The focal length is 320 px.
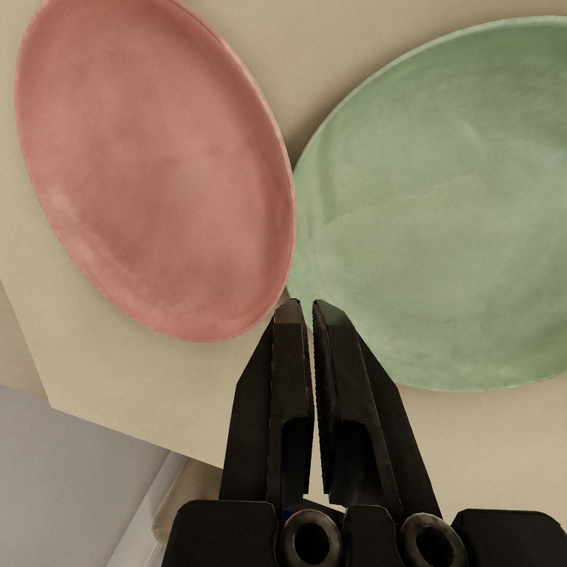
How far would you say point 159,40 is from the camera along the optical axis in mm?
154

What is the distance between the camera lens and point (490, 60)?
134mm

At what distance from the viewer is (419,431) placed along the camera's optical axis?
0.275 metres

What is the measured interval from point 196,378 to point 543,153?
0.304 meters

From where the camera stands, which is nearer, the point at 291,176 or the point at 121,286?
the point at 291,176

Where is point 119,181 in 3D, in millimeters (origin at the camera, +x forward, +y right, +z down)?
(213, -108, -67)

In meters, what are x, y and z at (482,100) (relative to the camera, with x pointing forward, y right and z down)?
(0.146, 0.090, -0.083)

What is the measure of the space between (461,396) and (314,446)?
15.0 centimetres

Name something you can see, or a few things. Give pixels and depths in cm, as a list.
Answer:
- pink plate (118, 167): 20.8 cm

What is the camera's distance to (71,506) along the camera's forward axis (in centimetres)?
89.2

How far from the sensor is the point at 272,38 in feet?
0.522

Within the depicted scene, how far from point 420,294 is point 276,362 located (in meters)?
0.165

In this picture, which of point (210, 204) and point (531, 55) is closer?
point (531, 55)

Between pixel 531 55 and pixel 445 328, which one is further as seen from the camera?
pixel 445 328

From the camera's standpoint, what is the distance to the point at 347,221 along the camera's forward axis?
19.0 cm

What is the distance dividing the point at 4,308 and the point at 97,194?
0.209 m

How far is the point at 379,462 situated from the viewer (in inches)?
1.88

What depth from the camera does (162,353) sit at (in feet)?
1.003
